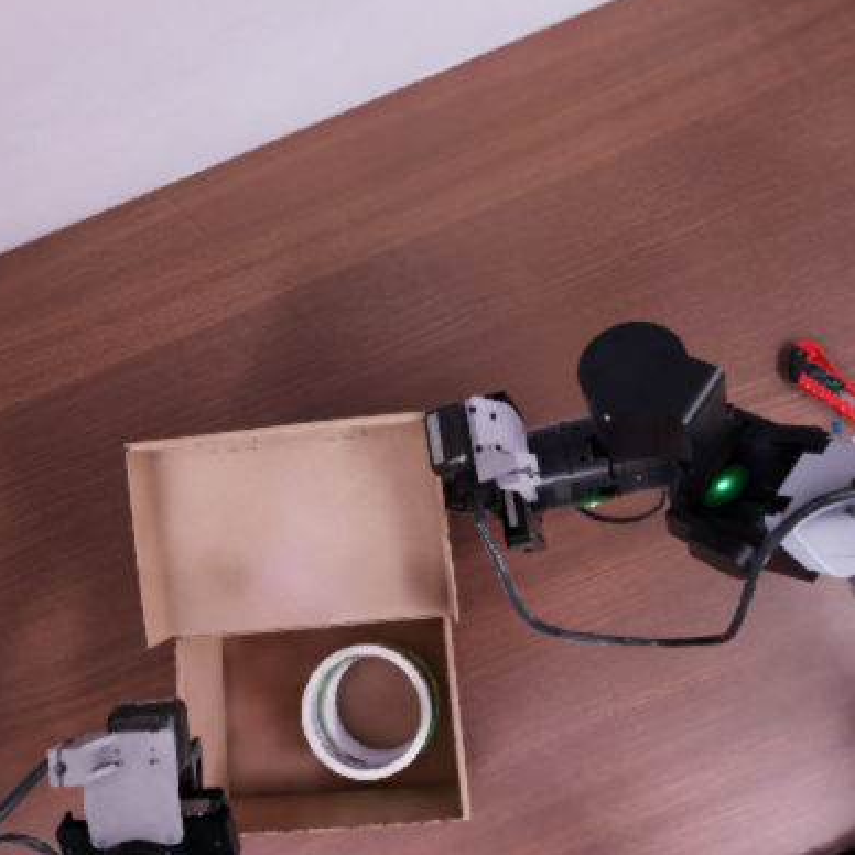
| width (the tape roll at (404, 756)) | 3.6 inches |
